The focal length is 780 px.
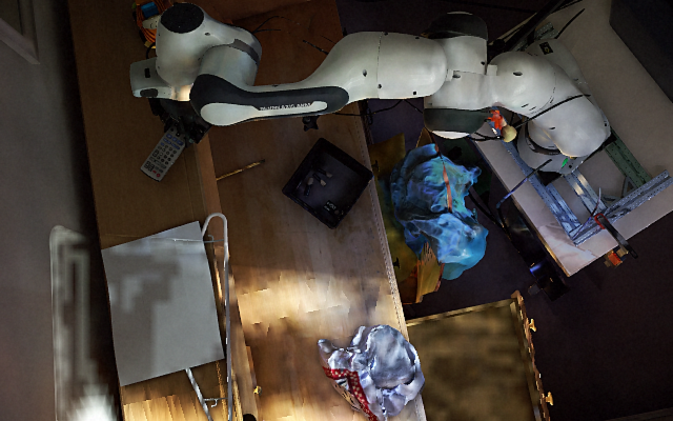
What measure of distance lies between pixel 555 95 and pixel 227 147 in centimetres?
93.7

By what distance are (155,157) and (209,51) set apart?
1.101ft

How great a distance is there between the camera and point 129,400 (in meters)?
1.53

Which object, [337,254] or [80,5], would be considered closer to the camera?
[80,5]

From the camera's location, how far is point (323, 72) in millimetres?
1271

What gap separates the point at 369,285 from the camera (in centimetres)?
193.5

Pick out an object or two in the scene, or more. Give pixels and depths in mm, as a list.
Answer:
- white cloth (367, 386): 1792 mm
- dark tray (347, 192): 1987 mm
- blue cloth (409, 199): 1983 mm

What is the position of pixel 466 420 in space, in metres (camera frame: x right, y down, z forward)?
(0.332, 0.536, 2.000)

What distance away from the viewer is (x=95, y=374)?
1.57 m

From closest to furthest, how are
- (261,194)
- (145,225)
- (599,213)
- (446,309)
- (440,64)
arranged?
(440,64)
(145,225)
(599,213)
(261,194)
(446,309)

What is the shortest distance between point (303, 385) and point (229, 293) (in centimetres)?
42.4

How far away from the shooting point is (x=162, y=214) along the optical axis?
1.60 meters

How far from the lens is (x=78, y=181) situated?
66.88 inches

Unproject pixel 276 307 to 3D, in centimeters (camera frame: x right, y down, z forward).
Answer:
(-15.1, 24.3, 195.8)

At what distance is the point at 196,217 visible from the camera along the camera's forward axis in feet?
5.21

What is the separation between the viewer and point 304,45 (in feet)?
6.84

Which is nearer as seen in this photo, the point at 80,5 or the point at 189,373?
the point at 189,373

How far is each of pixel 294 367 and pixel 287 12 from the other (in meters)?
0.94
